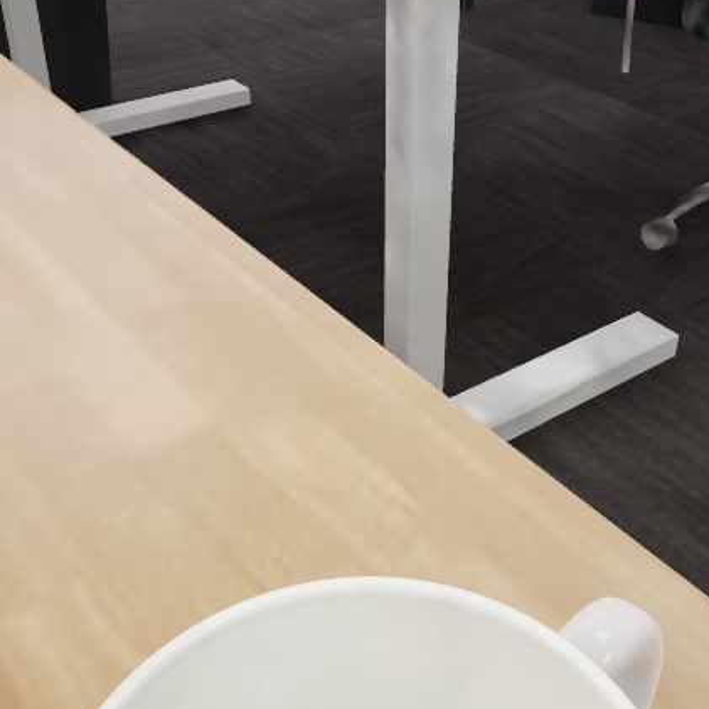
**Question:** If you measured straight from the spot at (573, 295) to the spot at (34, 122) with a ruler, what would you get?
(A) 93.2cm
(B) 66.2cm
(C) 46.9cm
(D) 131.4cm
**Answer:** (D)

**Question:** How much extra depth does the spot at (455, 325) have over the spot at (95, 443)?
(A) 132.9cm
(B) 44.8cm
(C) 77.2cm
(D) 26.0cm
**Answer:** (A)

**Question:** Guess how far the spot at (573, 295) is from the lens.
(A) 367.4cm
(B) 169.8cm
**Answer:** (B)

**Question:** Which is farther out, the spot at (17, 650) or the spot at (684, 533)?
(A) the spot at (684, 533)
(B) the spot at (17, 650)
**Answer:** (A)

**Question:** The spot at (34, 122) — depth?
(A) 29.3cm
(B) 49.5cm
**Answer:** (B)

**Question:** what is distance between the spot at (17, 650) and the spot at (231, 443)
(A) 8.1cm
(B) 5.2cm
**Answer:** (A)

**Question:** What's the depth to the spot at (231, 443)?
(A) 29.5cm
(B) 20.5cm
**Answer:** (A)

